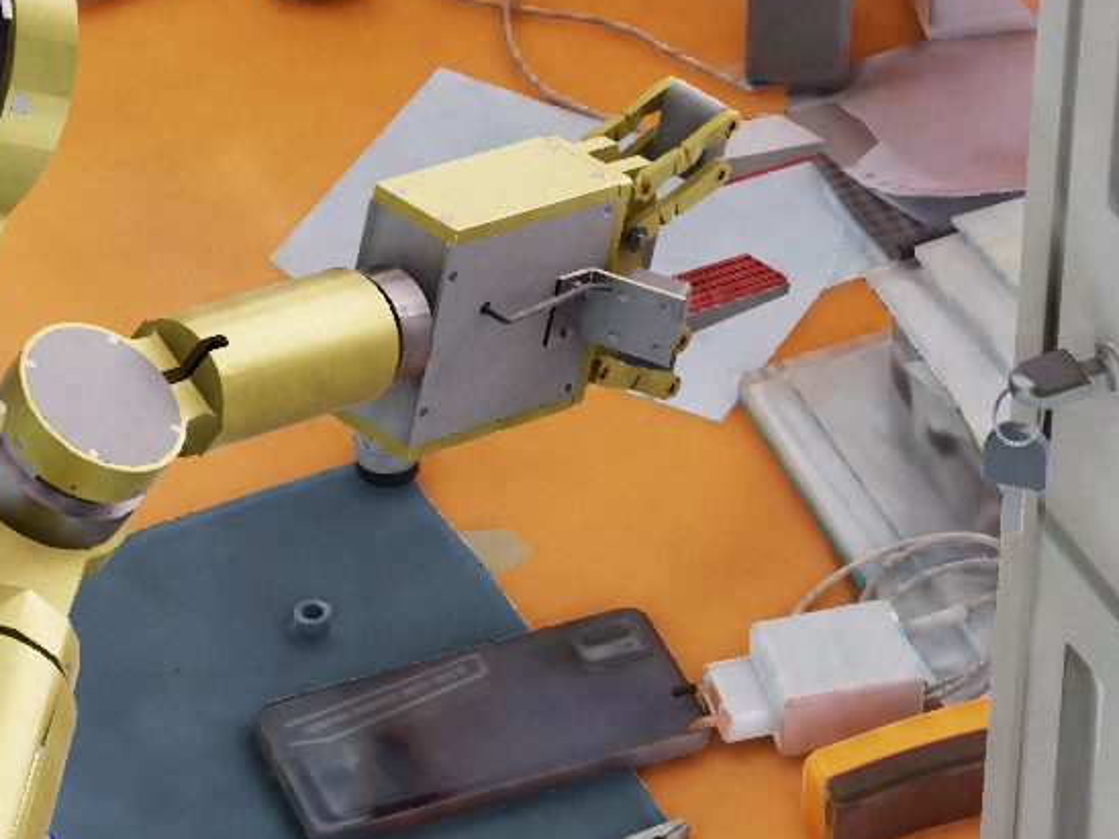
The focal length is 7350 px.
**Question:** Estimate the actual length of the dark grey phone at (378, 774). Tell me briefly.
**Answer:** That's around 0.16m.

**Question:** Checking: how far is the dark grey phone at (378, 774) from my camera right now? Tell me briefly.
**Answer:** Around 2.76m.

